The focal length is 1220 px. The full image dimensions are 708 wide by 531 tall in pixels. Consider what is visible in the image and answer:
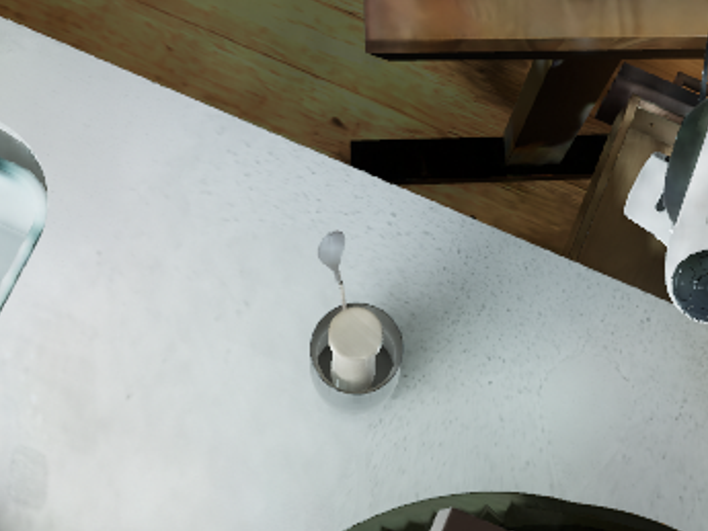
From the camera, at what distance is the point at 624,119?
1477mm

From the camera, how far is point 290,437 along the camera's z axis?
1169mm

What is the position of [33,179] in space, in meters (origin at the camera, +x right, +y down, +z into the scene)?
(-0.317, -0.086, 1.259)

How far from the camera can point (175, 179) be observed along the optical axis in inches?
48.20

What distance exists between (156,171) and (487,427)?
1.346 feet

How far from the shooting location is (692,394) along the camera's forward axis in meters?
1.18

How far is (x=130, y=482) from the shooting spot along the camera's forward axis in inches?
45.60

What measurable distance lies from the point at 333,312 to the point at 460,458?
0.23 meters

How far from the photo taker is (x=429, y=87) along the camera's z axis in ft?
7.28

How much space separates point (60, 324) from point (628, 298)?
55.2cm

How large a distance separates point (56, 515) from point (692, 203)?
640 mm

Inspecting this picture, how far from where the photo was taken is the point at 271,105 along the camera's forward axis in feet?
7.24

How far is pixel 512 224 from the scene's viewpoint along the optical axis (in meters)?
2.16

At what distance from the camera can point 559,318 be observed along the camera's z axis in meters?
1.20

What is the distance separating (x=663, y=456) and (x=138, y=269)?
1.776 ft

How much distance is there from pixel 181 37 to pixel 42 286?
1.12 meters

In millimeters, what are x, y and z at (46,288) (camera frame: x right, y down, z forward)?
(-290, 21, 1199)

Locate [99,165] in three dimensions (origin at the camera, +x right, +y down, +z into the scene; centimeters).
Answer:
(-24.7, -9.8, 122.7)
